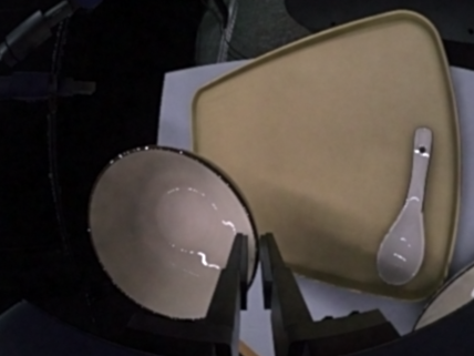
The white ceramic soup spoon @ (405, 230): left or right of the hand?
Right
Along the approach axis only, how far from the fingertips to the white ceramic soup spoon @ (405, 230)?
2.3 cm
